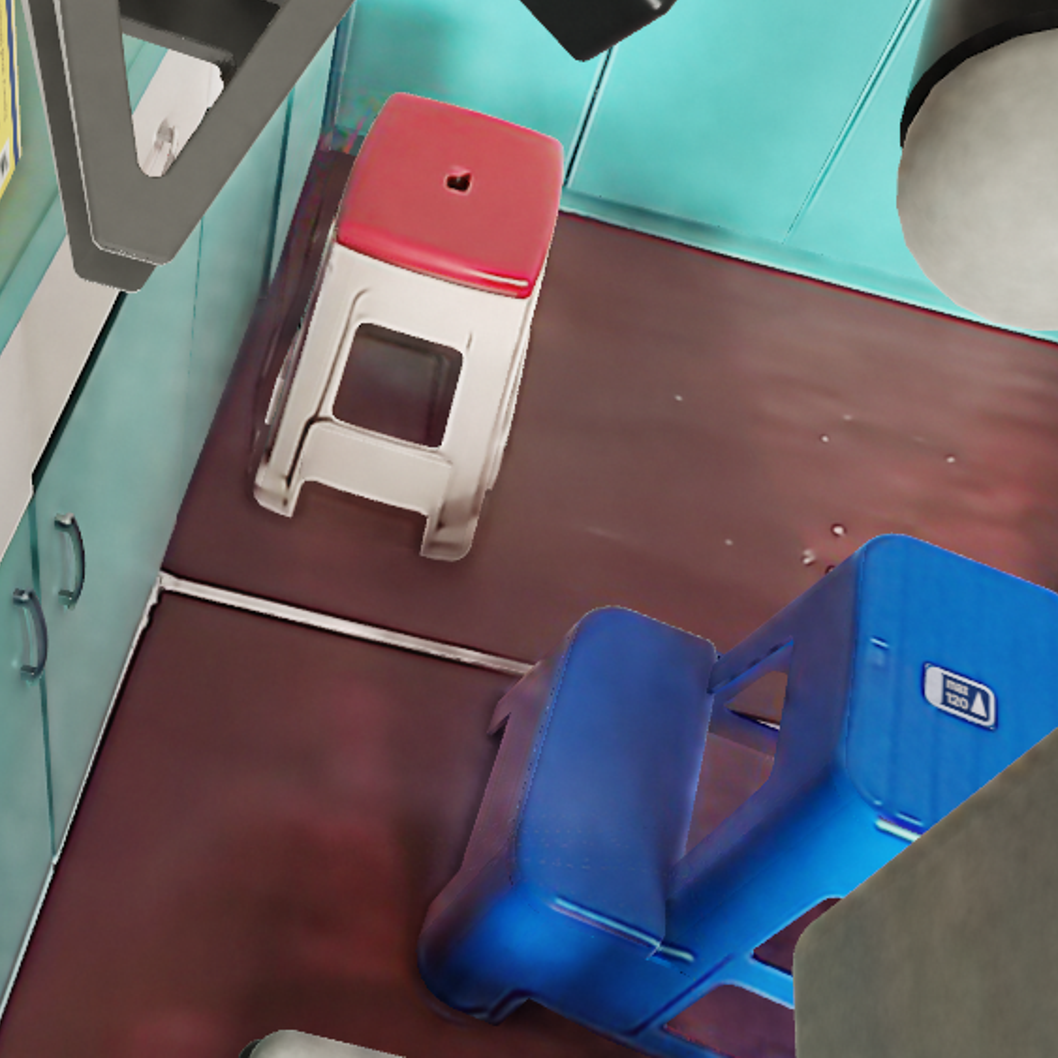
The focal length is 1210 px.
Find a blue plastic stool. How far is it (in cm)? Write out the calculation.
Location: (555, 902)
Endpoints: (485, 1022), (941, 549)
Size in pixels = sqrt((941 - 485)^2 + (1022 - 549)^2) = 657 px
True size: about 69.6 cm
Distance from the camera = focal length * true size / size in pixels = 1210 * 69.6 / 657 = 128.2 cm
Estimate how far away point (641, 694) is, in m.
1.355
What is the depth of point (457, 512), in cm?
169.9
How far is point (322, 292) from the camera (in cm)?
152.1
